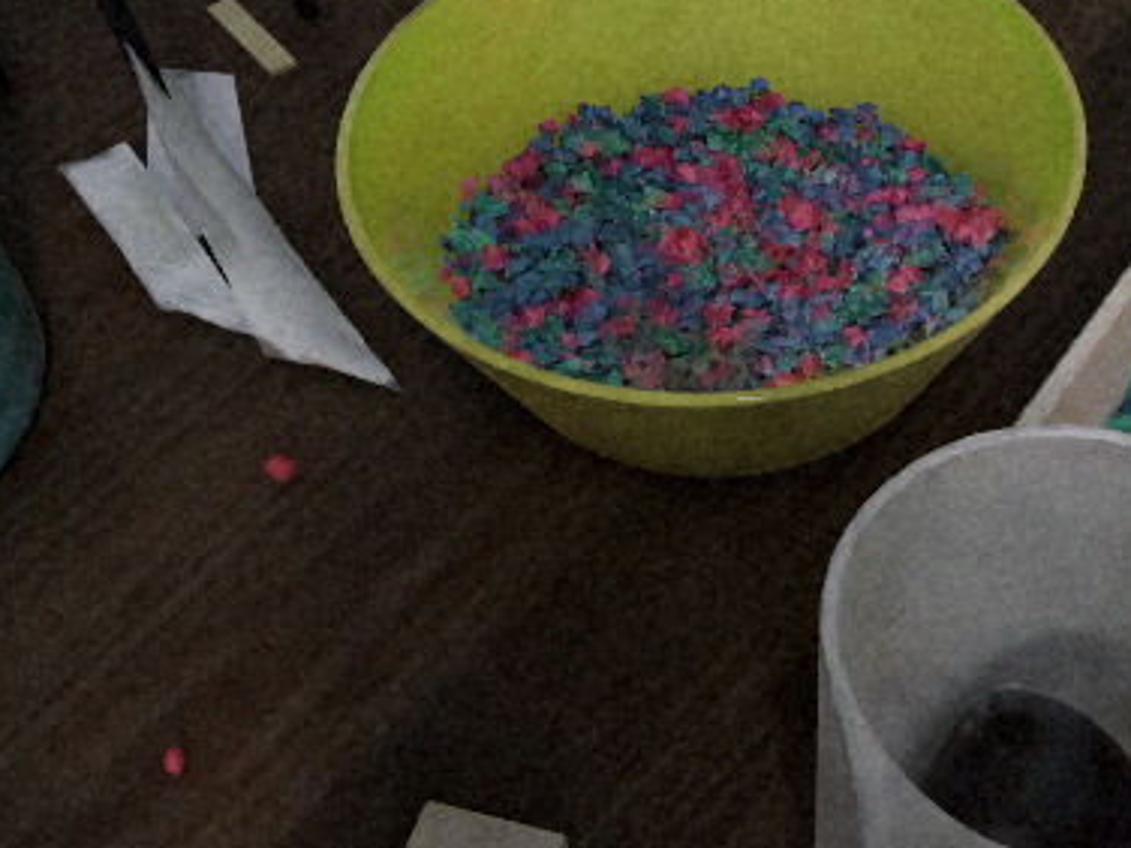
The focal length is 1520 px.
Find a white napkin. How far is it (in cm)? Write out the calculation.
Pixel: (275, 299)
Endpoints: (153, 299), (267, 213)
Size in pixels = sqrt((267 - 153)^2 + (299 - 213)^2) = 143 px
Physical size: about 3.9 cm
Distance from the camera = focal length * physical size / size in pixels = 1520 * 3.9 / 143 = 41.5 cm
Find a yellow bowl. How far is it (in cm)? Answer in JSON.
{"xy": [663, 34], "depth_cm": 42.1}
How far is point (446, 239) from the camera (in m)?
0.384
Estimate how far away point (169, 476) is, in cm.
38.6
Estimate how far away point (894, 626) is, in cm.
29.1
